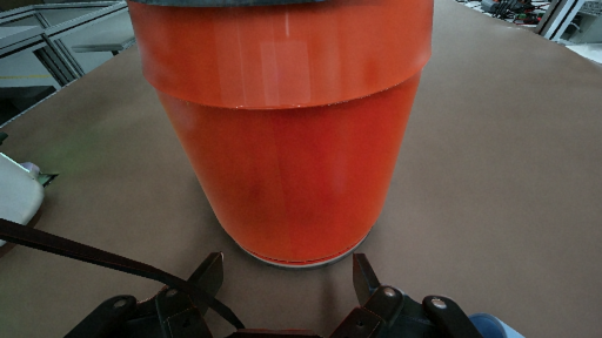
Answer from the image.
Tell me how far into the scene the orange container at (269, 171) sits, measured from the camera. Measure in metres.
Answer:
0.118
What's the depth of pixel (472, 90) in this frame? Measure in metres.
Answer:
0.432
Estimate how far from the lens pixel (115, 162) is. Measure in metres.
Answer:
0.334
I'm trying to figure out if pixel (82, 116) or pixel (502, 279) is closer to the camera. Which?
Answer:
pixel (502, 279)
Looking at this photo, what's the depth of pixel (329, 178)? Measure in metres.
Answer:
0.126
